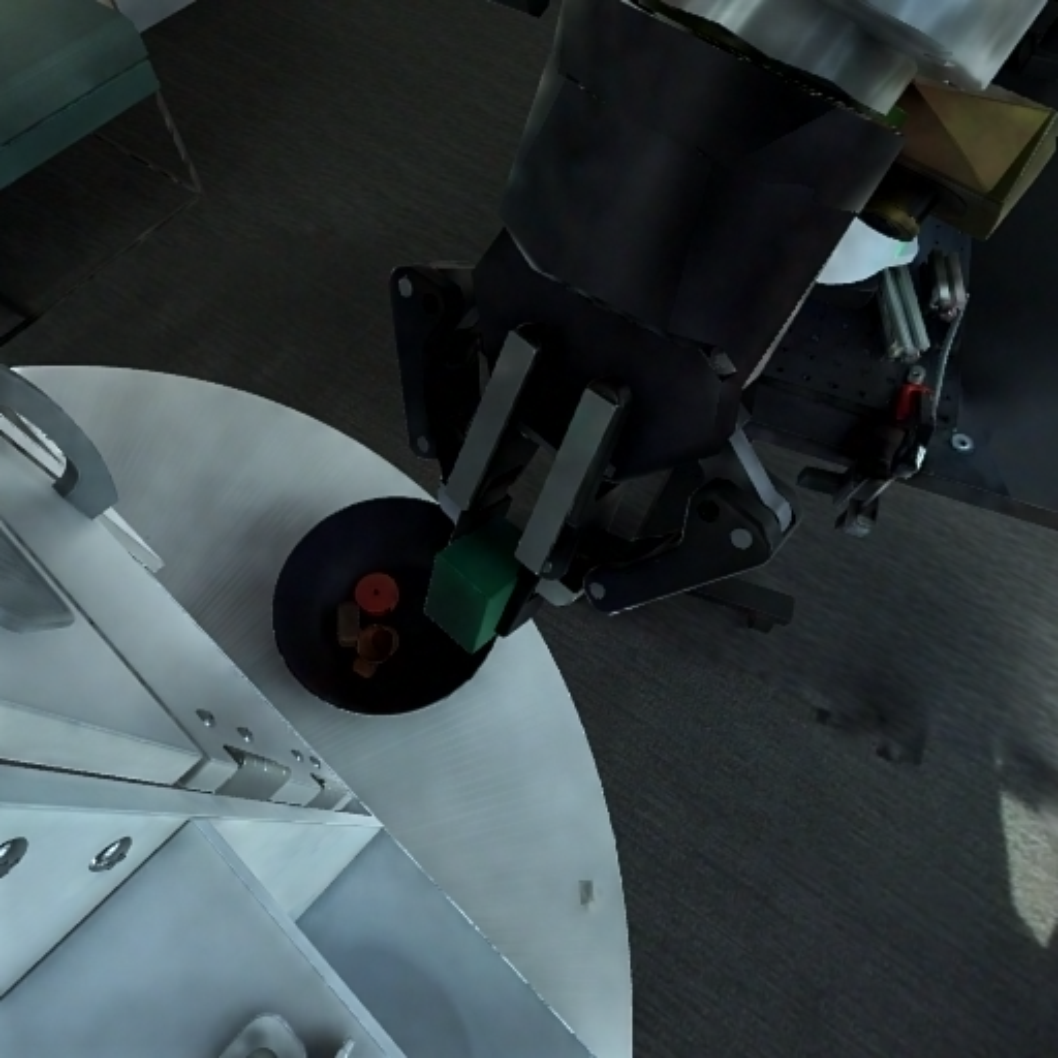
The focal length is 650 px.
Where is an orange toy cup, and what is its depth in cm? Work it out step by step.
Pixel: (385, 643)
Opposite edges: (352, 667), (391, 628)
Span in pixels = sqrt((391 - 352)^2 + (667 - 628)^2) = 55 px
Actual span ≈ 4.3 cm
Depth = focal length * actual span / span in pixels = 650 * 4.3 / 55 = 50.8 cm
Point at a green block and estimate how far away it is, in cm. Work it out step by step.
Pixel: (488, 579)
Opposite edges: (449, 634), (499, 514)
Span in pixels = sqrt((499 - 449)^2 + (634 - 514)^2) = 130 px
Actual span ≈ 4.5 cm
Depth = focal length * actual span / span in pixels = 650 * 4.5 / 130 = 22.5 cm
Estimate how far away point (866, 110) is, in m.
0.131
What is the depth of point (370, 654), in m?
0.516
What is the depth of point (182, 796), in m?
0.151
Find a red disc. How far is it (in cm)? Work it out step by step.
Pixel: (366, 602)
Opposite edges: (355, 594), (398, 594)
Span in pixels = 398 - 355 = 43 px
Actual span ≈ 3.5 cm
Depth = focal length * actual span / span in pixels = 650 * 3.5 / 43 = 52.9 cm
